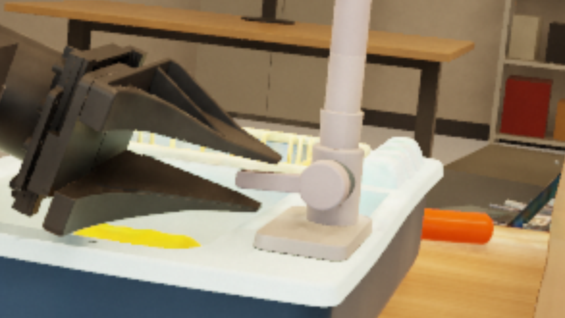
[request] How far off is the orange red toy sausage at (444, 228) from whoever took this picture?
[reply] about 37.5 inches
[request] I want to know how far the gray faucet spout at (342, 133) is from the camera.
[reply] about 23.4 inches
[request] i need the depth for point (103, 216)
[reply] about 21.6 inches
[request] Tell me the distance from the viewpoint to point (20, 234).
[reply] about 22.1 inches
